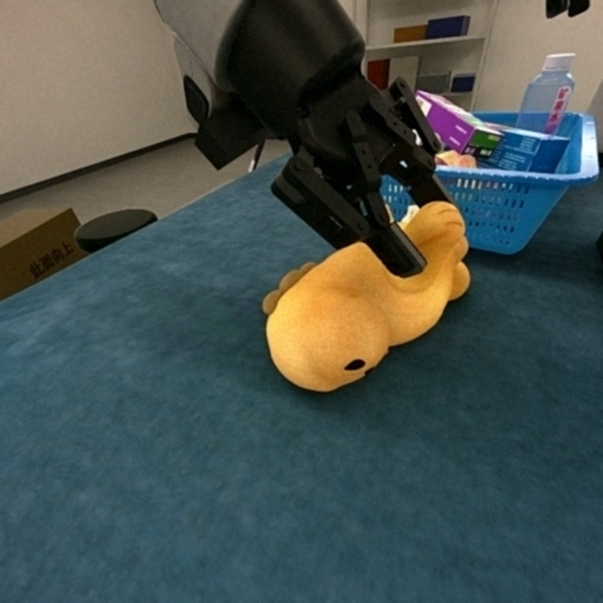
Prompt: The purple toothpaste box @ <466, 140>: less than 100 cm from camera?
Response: Yes.

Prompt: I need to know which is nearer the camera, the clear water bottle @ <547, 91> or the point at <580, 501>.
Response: The point at <580, 501>.

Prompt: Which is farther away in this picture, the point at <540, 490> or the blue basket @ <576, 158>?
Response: The blue basket @ <576, 158>.

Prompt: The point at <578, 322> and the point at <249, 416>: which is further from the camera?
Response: The point at <578, 322>.

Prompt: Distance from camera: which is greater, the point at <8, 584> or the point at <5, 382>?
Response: The point at <5, 382>.

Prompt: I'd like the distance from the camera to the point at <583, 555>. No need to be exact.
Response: 16 cm.

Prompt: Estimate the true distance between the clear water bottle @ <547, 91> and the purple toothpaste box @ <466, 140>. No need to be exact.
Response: 13 cm.

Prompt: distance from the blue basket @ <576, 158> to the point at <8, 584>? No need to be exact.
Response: 59 cm.

